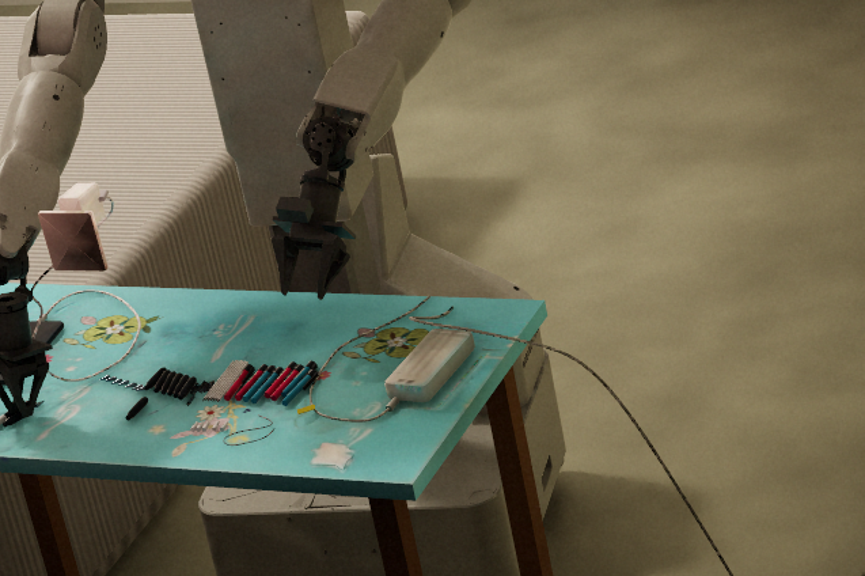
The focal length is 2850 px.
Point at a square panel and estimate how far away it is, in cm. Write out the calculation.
Pixel: (65, 249)
Edges: (69, 189), (75, 270)
Span in the image = √((75 - 69)² + (270 - 189)²) = 81 px
True span ≈ 10.5 cm
Distance = focal length × true span / span in the image = 2850 × 10.5 / 81 = 369.4 cm
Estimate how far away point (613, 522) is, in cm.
472.8
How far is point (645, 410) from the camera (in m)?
5.03
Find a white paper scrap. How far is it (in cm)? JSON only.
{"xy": [332, 451], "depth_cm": 369.9}
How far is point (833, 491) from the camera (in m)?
4.68
